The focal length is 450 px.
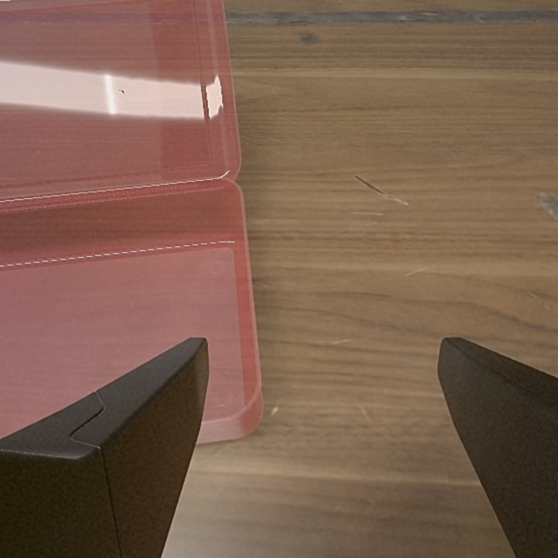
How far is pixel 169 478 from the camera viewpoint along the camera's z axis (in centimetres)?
8.0

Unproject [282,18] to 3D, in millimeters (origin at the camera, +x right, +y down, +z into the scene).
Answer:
(3, -221, 384)

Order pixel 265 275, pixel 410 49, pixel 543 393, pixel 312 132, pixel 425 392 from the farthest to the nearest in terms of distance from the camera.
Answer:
pixel 410 49
pixel 312 132
pixel 265 275
pixel 425 392
pixel 543 393

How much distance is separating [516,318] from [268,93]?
0.227 m

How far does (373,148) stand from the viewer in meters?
0.294

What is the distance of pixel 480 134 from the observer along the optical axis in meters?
0.298

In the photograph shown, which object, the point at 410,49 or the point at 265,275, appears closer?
the point at 265,275

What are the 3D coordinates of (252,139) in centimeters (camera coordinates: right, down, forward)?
(-1.8, -9.4, 30.2)

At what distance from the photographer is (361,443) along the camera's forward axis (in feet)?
0.630

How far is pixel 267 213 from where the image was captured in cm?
26.6

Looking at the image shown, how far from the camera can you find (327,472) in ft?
0.610

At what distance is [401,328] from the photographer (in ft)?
0.727

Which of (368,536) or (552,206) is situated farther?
(552,206)

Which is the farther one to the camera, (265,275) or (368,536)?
(265,275)

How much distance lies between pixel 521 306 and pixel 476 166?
4.00 inches

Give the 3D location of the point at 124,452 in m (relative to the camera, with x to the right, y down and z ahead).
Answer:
(-0.022, 0.024, 0.063)

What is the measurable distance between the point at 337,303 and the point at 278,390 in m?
0.055

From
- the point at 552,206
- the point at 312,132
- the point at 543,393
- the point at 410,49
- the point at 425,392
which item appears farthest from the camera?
the point at 410,49

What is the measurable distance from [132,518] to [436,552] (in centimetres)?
15.0

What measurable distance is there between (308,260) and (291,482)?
114mm

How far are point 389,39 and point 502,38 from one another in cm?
9.1

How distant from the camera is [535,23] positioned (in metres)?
0.370

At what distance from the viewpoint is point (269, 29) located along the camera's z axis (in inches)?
14.80
